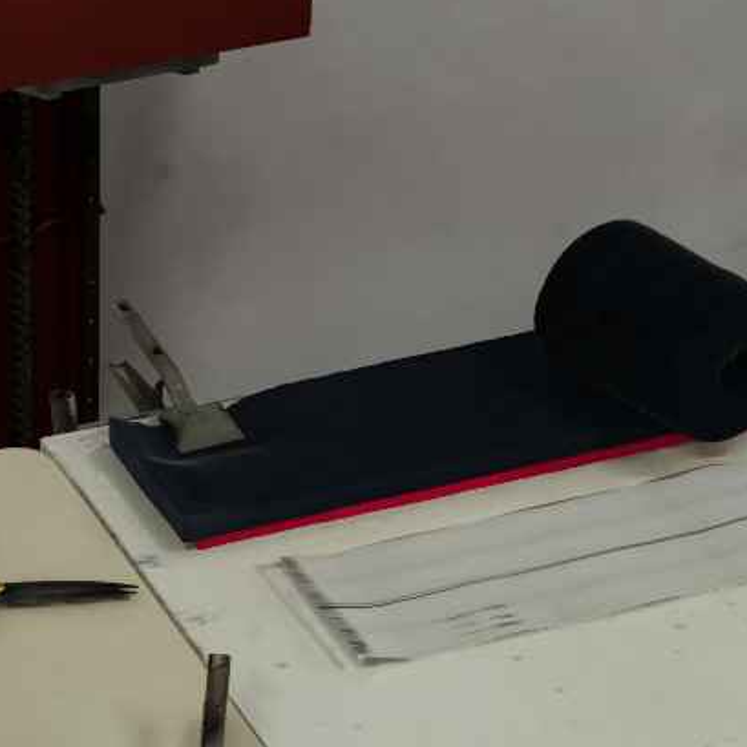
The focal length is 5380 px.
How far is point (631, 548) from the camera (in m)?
4.08
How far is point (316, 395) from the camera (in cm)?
421.8
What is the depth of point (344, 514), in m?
4.11
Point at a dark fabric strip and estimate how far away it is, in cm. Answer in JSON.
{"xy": [468, 413], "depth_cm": 419.8}
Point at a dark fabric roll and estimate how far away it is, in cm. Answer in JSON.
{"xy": [618, 340], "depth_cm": 413.2}
